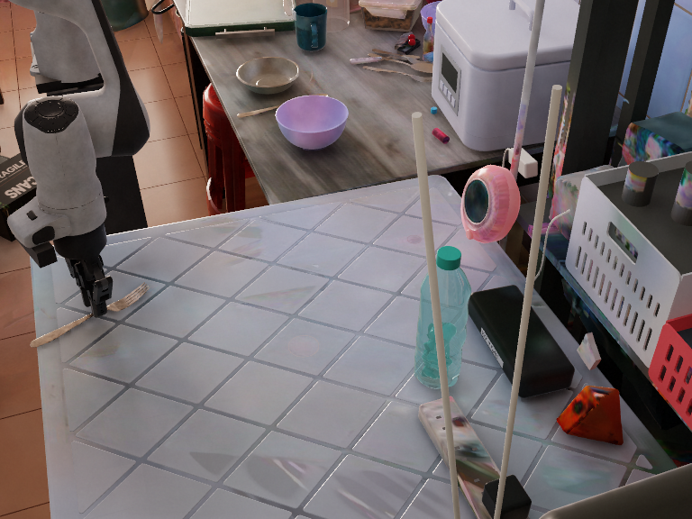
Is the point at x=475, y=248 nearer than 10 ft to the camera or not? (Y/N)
Y.
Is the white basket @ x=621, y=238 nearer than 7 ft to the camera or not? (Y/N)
Y.
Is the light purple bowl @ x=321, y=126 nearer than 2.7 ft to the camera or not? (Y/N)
N.
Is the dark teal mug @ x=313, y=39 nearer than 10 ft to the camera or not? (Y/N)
Y.
